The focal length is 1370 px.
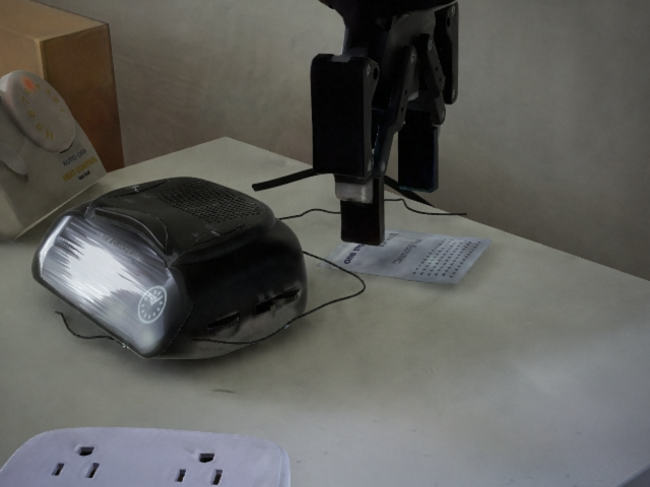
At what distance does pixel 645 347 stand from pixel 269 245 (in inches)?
7.28

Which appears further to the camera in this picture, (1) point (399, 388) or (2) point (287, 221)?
(2) point (287, 221)

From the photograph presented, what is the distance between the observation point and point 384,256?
749 mm

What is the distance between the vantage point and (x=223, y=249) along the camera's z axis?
64.6 cm

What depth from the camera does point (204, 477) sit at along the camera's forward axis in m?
0.481

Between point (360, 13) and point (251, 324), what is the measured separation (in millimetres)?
159

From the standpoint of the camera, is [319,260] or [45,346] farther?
[319,260]

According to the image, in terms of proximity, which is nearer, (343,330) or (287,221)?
(343,330)

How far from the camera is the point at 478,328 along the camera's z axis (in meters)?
0.672

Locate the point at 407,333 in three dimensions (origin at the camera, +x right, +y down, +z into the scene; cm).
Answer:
(4.0, 4.4, 67.0)

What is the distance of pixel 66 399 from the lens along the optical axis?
0.619 metres

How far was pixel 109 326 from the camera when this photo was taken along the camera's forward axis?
653mm

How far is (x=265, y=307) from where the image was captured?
25.73 inches

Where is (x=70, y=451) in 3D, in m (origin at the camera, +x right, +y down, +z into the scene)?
(-0.092, 0.076, 0.498)

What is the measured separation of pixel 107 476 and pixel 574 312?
289 millimetres

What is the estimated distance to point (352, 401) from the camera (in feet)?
2.000

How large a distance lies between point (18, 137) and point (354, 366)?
0.284 meters
